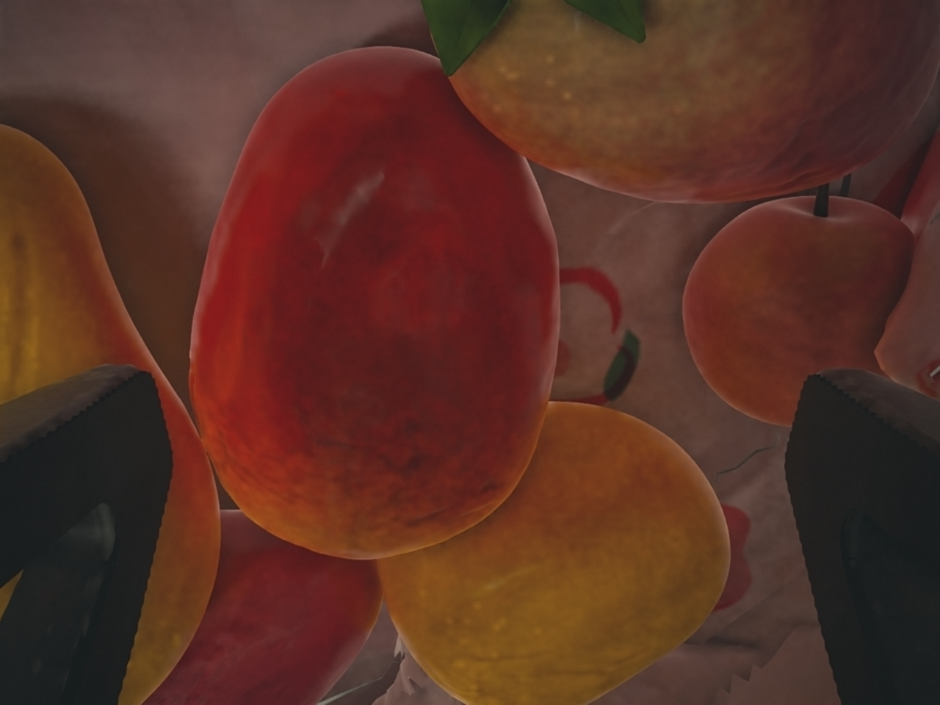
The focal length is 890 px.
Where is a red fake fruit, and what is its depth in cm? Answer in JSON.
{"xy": [432, 407], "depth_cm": 11.2}
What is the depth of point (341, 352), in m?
0.105
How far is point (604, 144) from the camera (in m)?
0.090
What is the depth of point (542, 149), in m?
0.094
